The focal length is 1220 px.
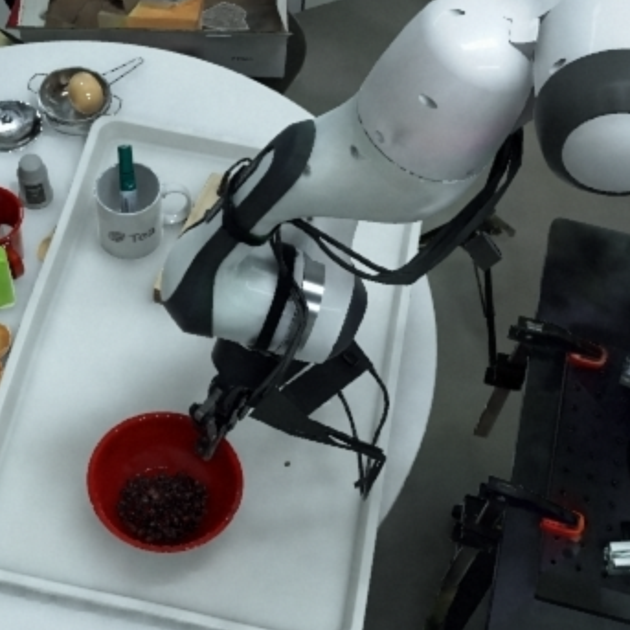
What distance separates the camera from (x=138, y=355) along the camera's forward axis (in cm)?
144.0

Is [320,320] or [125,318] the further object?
[125,318]

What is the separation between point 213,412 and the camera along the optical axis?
4.086 ft

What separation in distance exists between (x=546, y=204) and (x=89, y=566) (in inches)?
60.65

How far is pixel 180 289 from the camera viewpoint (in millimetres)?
1038

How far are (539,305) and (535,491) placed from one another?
230 mm

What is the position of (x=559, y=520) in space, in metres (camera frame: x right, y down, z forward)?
(0.242, 0.204, 1.239)

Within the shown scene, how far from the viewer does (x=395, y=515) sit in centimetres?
216.3

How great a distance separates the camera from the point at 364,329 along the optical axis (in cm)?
149.1

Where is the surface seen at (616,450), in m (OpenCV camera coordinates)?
(0.313, 0.141, 1.303)

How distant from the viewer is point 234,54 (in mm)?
1970

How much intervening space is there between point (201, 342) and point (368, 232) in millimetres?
272

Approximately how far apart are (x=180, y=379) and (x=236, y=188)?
48.8 cm

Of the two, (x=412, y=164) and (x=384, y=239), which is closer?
(x=412, y=164)

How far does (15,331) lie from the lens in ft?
4.75

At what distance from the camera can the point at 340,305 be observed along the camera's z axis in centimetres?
106.7

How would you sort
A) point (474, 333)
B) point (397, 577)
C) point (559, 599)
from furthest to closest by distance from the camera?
point (474, 333)
point (397, 577)
point (559, 599)
